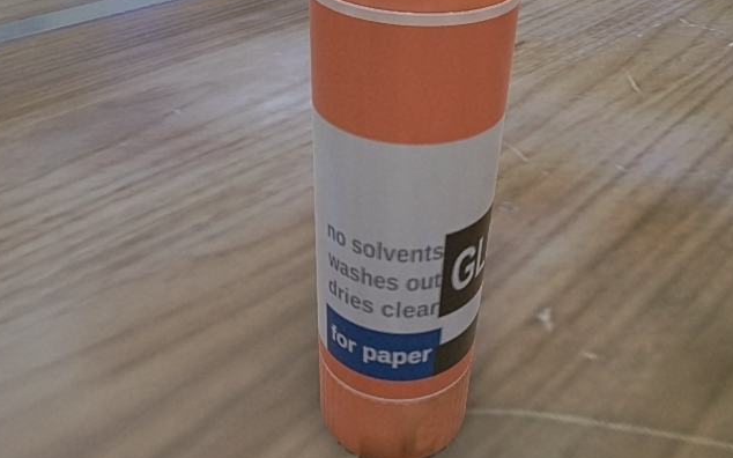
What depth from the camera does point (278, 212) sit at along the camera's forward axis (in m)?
0.180

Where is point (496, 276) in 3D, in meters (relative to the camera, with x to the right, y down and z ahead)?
(0.029, 0.011, 0.162)

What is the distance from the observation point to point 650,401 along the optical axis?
134 mm

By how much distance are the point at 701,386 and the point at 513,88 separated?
129mm

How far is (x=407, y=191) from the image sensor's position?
0.090 m

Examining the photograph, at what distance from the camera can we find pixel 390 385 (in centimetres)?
11.2

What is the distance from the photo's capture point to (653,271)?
0.538 feet

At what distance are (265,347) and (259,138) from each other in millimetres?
83

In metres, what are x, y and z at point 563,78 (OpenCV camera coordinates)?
(0.069, -0.052, 0.247)

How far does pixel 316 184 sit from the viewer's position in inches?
3.97

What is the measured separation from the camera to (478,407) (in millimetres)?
133

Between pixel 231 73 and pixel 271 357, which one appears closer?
pixel 271 357

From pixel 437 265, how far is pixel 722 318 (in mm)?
86

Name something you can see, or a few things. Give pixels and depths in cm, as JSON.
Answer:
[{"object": "orange glue stick", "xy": [414, 187], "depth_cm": 9.0}]

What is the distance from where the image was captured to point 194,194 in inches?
7.32

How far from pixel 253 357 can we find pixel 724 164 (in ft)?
0.471

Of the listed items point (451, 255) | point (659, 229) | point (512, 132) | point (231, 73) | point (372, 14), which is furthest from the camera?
point (231, 73)

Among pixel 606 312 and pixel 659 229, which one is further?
pixel 659 229
